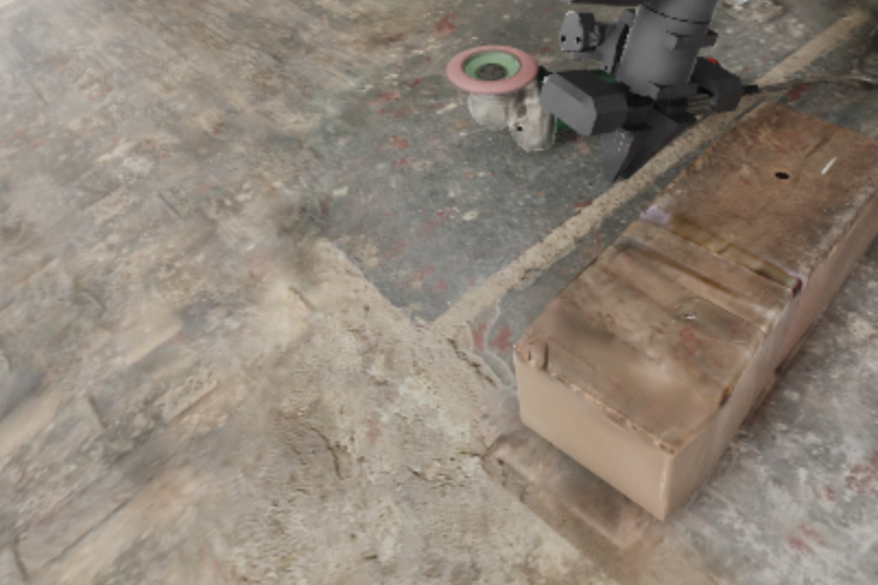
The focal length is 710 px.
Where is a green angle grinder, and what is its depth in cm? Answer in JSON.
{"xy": [481, 75], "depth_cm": 80.1}
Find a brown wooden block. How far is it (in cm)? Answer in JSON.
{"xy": [627, 402], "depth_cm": 48.6}
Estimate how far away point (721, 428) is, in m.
0.51
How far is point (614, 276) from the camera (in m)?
0.57
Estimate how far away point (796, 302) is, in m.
0.56
